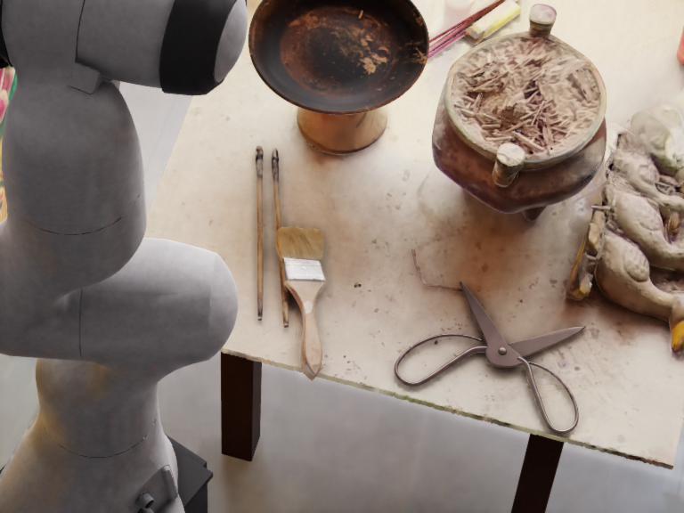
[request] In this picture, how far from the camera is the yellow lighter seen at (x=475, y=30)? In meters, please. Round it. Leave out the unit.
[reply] 2.5
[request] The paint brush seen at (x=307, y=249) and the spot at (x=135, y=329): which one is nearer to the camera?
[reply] spot at (x=135, y=329)
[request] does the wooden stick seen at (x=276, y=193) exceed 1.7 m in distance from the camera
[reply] Yes
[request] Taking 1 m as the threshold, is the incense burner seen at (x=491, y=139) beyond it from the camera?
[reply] Yes
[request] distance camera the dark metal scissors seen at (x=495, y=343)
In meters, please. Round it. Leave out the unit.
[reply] 2.2
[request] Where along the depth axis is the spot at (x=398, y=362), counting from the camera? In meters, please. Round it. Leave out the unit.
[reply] 2.2
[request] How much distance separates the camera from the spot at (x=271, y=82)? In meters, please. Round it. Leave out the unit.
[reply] 2.3
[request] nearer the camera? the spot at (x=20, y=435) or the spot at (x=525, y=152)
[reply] spot at (x=525, y=152)
